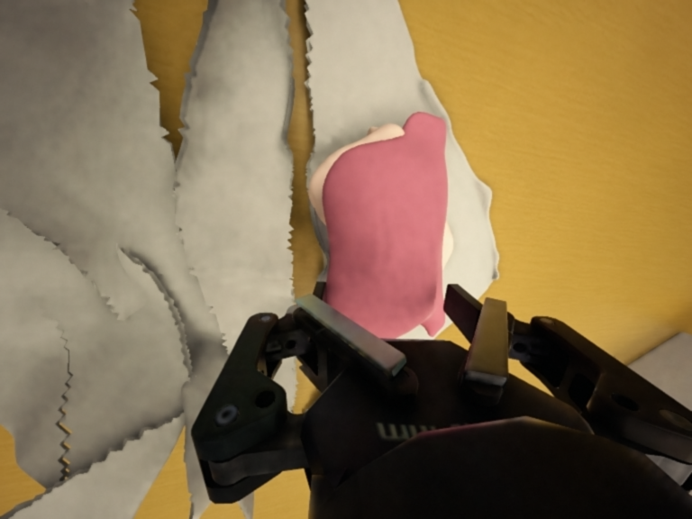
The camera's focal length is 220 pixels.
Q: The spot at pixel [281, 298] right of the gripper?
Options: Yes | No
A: No
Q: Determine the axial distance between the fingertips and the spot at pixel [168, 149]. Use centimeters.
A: 0.5cm.
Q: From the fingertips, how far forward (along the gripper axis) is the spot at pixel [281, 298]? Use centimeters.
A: 1.6cm.
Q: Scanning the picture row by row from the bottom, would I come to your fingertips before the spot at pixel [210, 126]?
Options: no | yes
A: yes
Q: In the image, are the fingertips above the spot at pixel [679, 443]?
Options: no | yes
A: yes
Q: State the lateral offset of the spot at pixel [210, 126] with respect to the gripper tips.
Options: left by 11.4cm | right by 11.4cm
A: left by 11.4cm
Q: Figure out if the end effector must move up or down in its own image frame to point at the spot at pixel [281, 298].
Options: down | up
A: down
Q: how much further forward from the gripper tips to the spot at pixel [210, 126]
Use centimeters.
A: 0.5cm.
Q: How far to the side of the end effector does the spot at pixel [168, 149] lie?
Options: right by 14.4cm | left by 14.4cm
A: left by 14.4cm
